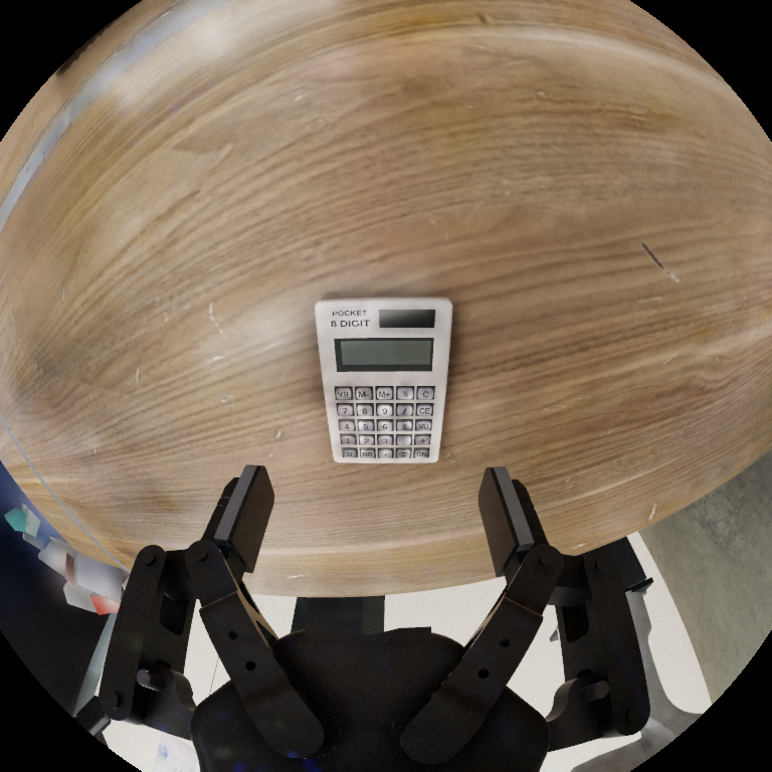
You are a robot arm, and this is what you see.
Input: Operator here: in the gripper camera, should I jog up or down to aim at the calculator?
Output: up
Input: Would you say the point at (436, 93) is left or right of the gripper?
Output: right
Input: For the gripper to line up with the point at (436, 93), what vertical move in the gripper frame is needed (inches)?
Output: 5.8 inches up
